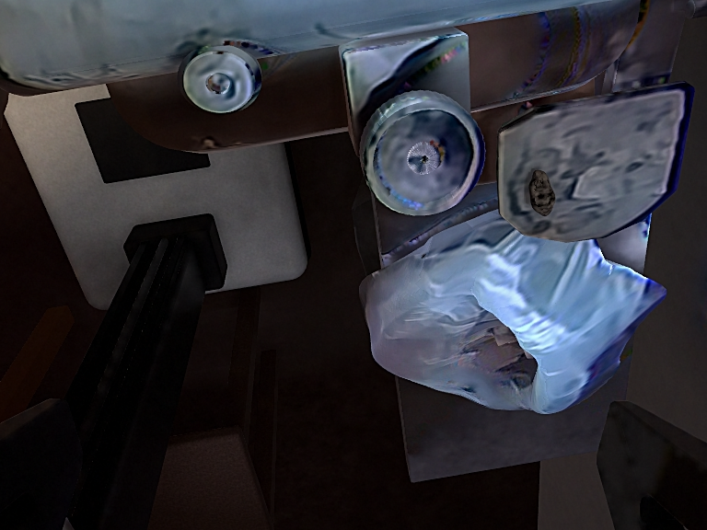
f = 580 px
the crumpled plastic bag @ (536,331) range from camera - 44.3 cm
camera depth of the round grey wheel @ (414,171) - 23.4 cm
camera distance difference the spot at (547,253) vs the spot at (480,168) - 22.1 cm
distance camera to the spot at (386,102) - 23.1 cm
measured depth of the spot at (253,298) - 134.8 cm
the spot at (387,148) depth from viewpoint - 22.9 cm
